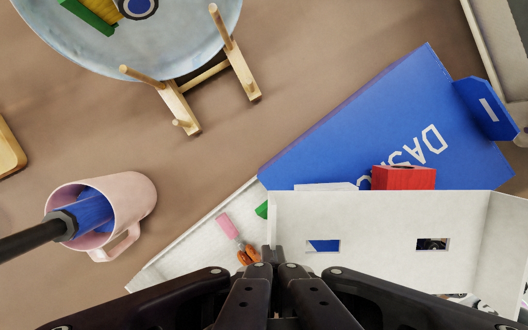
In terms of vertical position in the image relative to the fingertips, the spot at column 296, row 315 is further down.
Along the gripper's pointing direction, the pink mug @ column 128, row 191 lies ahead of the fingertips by 13 centimeters.
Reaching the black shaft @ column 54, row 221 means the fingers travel 21 centimeters left, 1 centimeter up and 7 centimeters forward.
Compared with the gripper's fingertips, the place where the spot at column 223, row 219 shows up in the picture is higher.
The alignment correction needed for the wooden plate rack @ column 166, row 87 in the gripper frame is 13 centimeters left and 18 centimeters up.
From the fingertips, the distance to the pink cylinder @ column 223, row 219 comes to 19 centimeters.
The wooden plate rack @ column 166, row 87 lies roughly 25 centimeters from the fingertips.
